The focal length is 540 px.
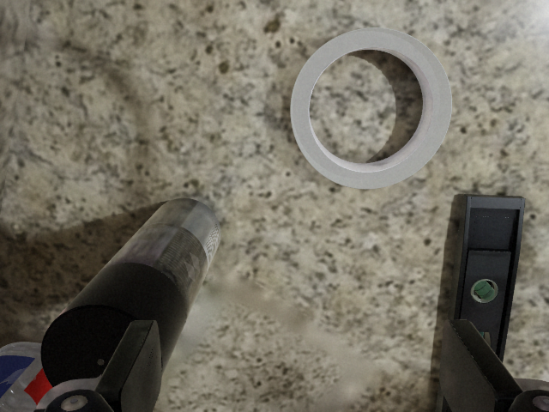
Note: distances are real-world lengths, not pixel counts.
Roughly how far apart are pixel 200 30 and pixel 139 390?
27.5 cm

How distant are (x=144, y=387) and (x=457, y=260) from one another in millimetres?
292

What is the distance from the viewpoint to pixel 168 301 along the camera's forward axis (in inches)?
9.69

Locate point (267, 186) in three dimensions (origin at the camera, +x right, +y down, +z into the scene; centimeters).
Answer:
(-0.5, -1.4, 37.8)

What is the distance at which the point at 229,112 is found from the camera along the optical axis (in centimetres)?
36.6

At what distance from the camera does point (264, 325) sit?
0.407m

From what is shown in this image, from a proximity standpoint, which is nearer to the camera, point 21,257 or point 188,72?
point 188,72

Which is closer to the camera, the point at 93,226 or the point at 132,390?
the point at 132,390

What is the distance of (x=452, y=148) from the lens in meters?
0.365

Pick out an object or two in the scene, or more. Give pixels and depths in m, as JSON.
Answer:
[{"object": "cylindrical container", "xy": [194, 245], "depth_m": 0.314}, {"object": "black spirit level", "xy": [485, 246], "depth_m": 0.373}]

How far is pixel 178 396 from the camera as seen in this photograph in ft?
1.401

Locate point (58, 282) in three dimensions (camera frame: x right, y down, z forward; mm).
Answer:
(-163, 58, 405)

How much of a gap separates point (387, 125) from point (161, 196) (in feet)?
0.543

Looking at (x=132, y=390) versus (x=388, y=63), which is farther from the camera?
(x=388, y=63)

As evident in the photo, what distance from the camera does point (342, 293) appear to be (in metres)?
0.397

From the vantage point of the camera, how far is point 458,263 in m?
0.375

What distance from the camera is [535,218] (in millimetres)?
375

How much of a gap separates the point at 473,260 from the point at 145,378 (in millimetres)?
290
